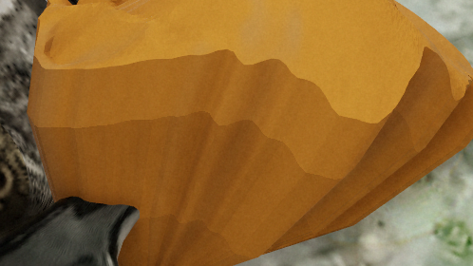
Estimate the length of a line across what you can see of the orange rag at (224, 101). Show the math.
Actual size ≈ 10.3 cm
Edges: (43, 167), (433, 26)
Size in pixels = √((433 − 43)² + (167 − 26)²) = 415 px
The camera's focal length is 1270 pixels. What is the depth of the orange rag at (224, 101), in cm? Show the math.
Distance = focal length × actual size / size in pixels = 1270 × 10.3 / 415 = 31.5 cm
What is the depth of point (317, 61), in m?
0.292
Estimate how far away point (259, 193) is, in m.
0.309
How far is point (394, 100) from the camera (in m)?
0.295
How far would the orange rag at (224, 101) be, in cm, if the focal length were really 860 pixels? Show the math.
Distance = focal length × actual size / size in pixels = 860 × 10.3 / 415 = 21.3 cm
